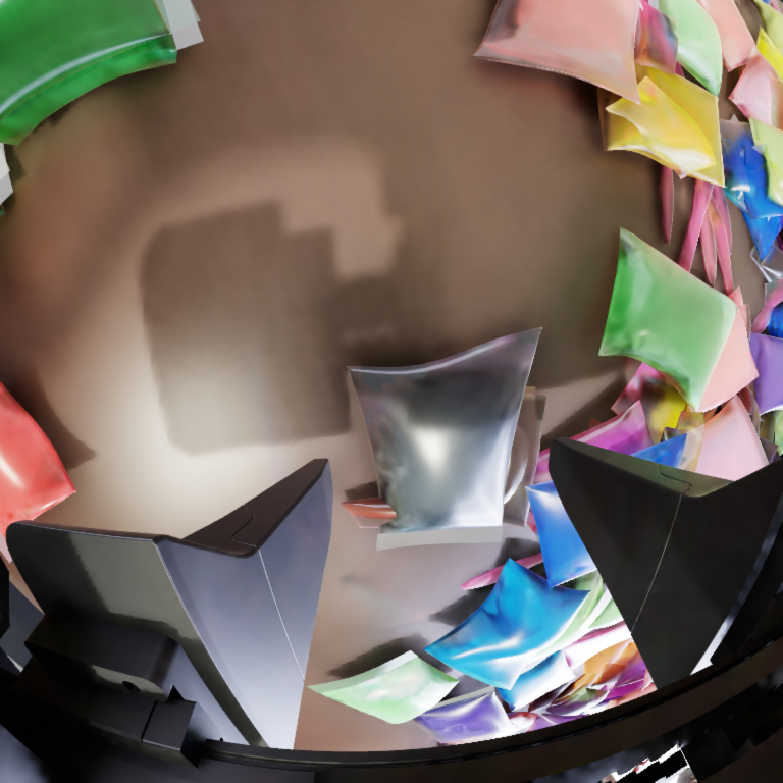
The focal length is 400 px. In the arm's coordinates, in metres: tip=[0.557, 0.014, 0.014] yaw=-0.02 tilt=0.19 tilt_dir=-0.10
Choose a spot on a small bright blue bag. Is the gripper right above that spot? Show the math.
Small bright blue bag: pixel (504, 621)
Going straight down, the gripper lands at: (440, 462)
Error right in the picture ≈ 0.029 m
Error up in the picture ≈ -0.082 m
Picture right, in the arm's axes = (cos(yaw), sin(yaw)) = (cos(-0.02), sin(-0.02)) = (1.000, -0.020)
Picture up, in the arm's axes = (-sin(yaw), cos(yaw)) = (0.020, 1.000)
Move = error right × picture right + error up × picture up = 0.029 × (1.000, -0.020) + (-0.082) × (0.020, 1.000) = (0.027, -0.083) m
New position = tip + move = (0.557, 0.014) + (0.027, -0.083) = (0.584, -0.069) m
Distance to move = √(0.027² + (-0.083)²) = 0.087 m
Lined up (within 0.02 m)? 0.087 ≥ 0.02, so no
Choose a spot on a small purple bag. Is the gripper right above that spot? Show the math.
Small purple bag: pixel (475, 713)
Going straight down, the gripper lands at: (440, 462)
Error right in the picture ≈ 0.024 m
Error up in the picture ≈ -0.171 m
Picture right, in the arm's axes = (cos(yaw), sin(yaw)) = (cos(-0.02), sin(-0.02)) = (1.000, -0.020)
Picture up, in the arm's axes = (-sin(yaw), cos(yaw)) = (0.020, 1.000)
Move = error right × picture right + error up × picture up = 0.024 × (1.000, -0.020) + (-0.171) × (0.020, 1.000) = (0.021, -0.171) m
New position = tip + move = (0.557, 0.014) + (0.021, -0.171) = (0.578, -0.157) m
Distance to move = √(0.021² + (-0.171)²) = 0.172 m
Lined up (within 0.02 m)? 0.172 ≥ 0.02, so no
